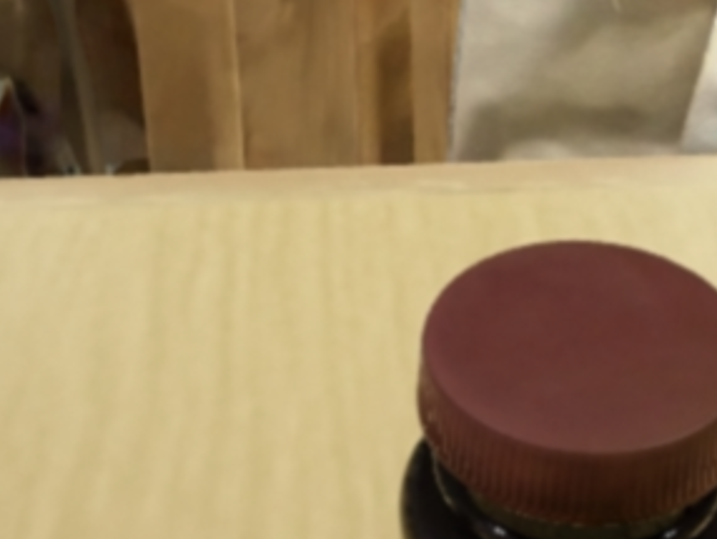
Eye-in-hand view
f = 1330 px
Tell me the distance between the camera and the dark red bottle cap at column 587, row 437. Reply in plain English. -> In this image, the depth of the dark red bottle cap at column 587, row 437 is roughly 5.8 inches.
Estimate depth: the spot at pixel column 592, row 317. Reply in plain English. -> The spot at pixel column 592, row 317 sits 6.5 inches from the camera.
Distance between the dark red bottle cap at column 587, row 437 and the spot at pixel column 550, row 63 please
Reply in plain English. -> Measured point to point, the dark red bottle cap at column 587, row 437 and the spot at pixel column 550, row 63 are 12.1 inches apart.
Let me know the depth of the spot at pixel column 520, row 184. Reply in plain English. -> Looking through the camera, the spot at pixel column 520, row 184 is about 14.0 inches away.
Could you work out the distance between the spot at pixel column 520, row 184 and the spot at pixel column 392, row 269? Reply in plain English. -> The segment joining the spot at pixel column 520, row 184 and the spot at pixel column 392, row 269 has a length of 2.0 inches.
Please give distance of the spot at pixel column 650, row 219 from the spot at pixel column 592, row 317. Reply in plain English. -> From the spot at pixel column 650, row 219 to the spot at pixel column 592, row 317 it is 7.2 inches.
